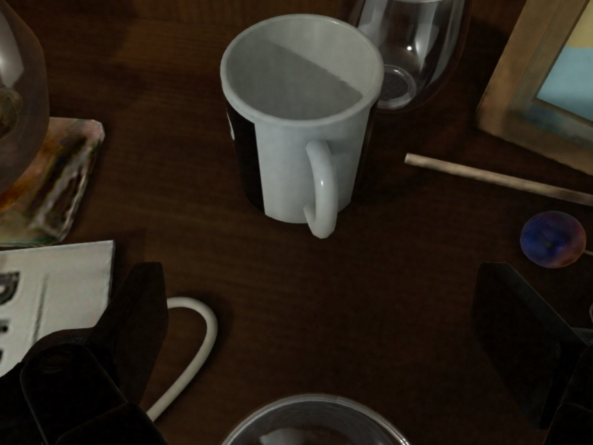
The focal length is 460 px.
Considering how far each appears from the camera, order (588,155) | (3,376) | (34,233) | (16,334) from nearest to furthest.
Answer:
(3,376), (16,334), (34,233), (588,155)

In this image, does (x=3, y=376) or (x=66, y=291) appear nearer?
(x=3, y=376)

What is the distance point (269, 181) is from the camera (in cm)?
24.7

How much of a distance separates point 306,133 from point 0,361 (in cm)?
19.1

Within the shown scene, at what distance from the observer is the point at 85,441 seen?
58mm

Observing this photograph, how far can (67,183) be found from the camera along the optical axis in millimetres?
290

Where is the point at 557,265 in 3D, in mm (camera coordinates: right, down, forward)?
(141, 23, 251)

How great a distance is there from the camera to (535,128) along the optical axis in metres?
0.298

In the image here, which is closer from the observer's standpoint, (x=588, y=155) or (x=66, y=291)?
(x=66, y=291)

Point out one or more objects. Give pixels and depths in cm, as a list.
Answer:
- mug [313,96]: 28.8 cm
- pale stick [539,190]: 28.9 cm

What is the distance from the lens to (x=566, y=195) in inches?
11.28

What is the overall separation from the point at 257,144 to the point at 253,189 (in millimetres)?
46

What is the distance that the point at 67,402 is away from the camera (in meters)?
0.069

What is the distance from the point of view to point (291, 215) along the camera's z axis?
0.271 metres

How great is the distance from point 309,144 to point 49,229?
0.564 feet

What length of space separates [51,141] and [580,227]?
1.081 feet

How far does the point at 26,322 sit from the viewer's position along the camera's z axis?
0.238 meters

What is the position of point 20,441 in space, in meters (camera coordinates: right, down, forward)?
(-0.046, 0.036, 0.075)
